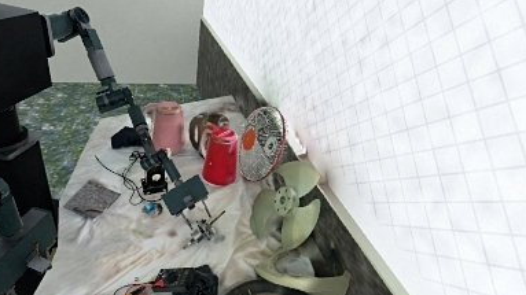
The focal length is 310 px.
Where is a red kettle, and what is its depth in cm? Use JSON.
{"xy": [220, 162], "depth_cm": 136.7}
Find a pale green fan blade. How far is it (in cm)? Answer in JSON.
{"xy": [295, 233], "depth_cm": 112.7}
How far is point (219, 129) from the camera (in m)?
1.39
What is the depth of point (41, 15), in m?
1.04
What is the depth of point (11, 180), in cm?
106.1
